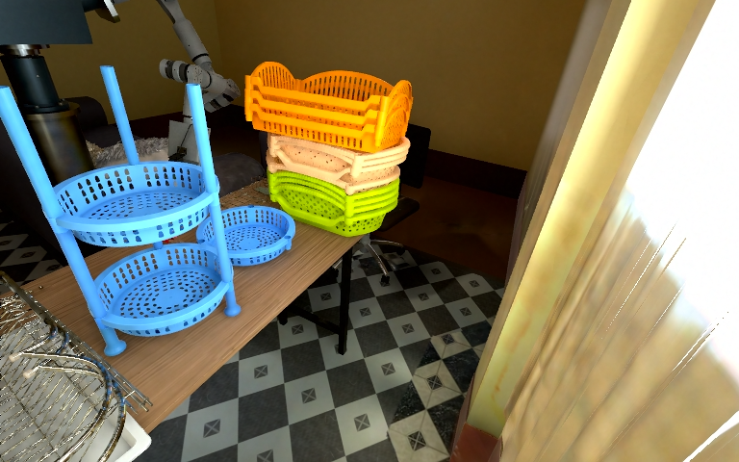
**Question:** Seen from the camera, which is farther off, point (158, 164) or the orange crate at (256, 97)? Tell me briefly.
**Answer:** It's the orange crate at (256, 97).

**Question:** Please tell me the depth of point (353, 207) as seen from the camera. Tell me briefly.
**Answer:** Looks like 110.9 cm.

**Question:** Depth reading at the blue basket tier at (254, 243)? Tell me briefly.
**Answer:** I'd estimate 111.2 cm.

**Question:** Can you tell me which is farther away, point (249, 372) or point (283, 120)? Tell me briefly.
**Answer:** Point (249, 372) is farther.

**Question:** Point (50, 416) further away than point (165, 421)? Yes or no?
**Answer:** no

